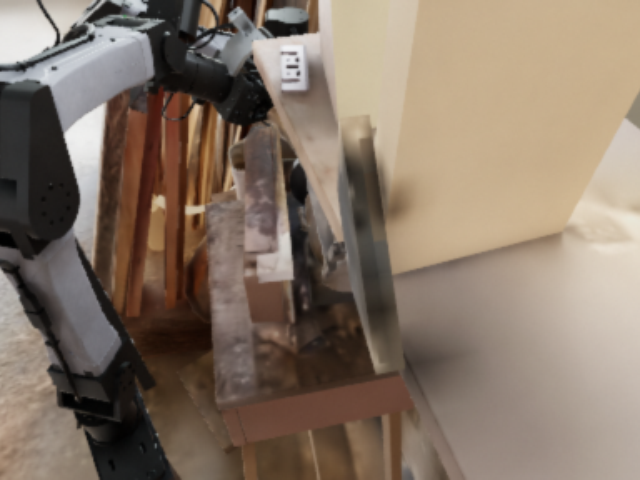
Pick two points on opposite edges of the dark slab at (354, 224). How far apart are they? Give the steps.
Actual size ≈ 16.6 cm
Edge pixels: (339, 118), (375, 373)
Size in pixels = √((375 - 339)² + (373 - 118)²) = 258 px
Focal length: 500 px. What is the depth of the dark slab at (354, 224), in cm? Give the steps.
Distance from the camera = focal length · actual size / size in pixels = 500 · 16.6 / 258 = 32.2 cm
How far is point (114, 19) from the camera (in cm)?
56.0
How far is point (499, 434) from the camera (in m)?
0.29
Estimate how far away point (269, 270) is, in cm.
67.0
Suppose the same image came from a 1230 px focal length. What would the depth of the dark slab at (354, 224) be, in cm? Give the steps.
Distance from the camera = focal length · actual size / size in pixels = 1230 · 16.6 / 258 = 79.1 cm
